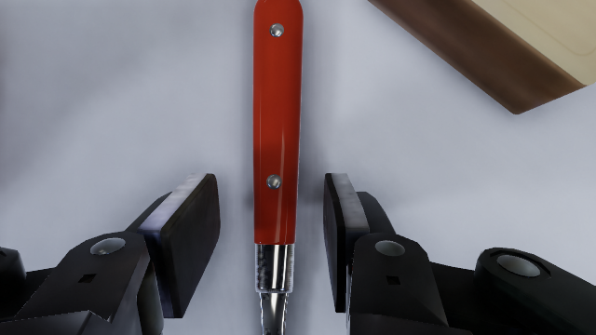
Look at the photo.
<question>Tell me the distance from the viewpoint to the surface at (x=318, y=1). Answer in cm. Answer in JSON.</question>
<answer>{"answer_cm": 12.1}</answer>
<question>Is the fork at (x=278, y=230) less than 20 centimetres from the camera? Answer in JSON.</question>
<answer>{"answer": true}</answer>
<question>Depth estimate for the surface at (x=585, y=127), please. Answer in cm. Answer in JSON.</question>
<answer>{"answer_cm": 11.5}</answer>
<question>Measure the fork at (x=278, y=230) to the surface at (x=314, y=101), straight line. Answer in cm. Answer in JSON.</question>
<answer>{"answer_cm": 4.8}</answer>
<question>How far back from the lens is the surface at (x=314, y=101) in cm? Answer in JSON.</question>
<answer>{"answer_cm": 11.7}</answer>
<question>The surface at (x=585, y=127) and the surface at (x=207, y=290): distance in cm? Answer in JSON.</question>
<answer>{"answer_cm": 14.6}</answer>
